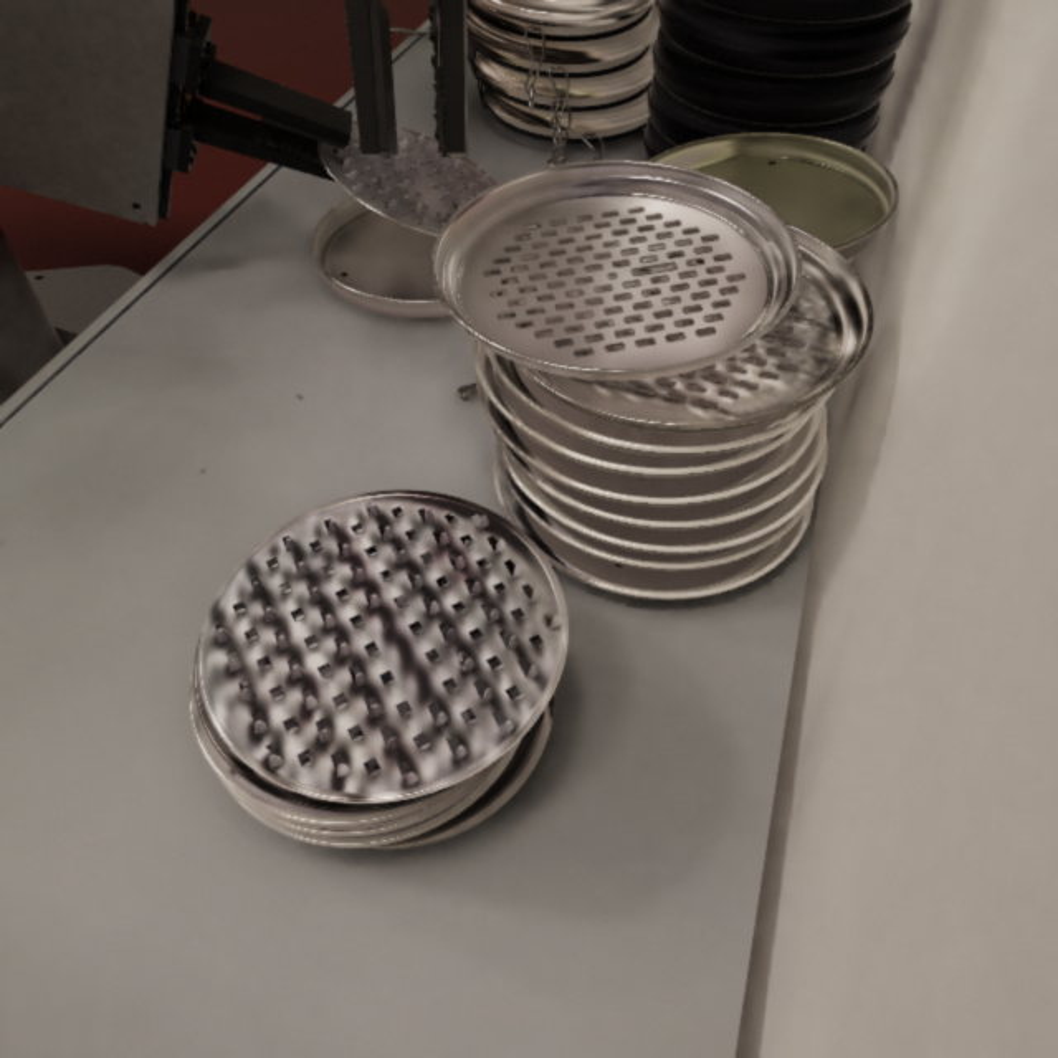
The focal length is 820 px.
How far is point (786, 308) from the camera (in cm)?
31.0
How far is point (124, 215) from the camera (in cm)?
46.4
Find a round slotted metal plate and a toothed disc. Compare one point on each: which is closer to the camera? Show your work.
Round slotted metal plate: pixel (586, 192), depth ≈ 38.8 cm
Toothed disc: pixel (412, 670), depth ≈ 25.9 cm
Compare the depths: 25.9 < 38.8
Answer: toothed disc
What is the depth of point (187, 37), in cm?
40.5
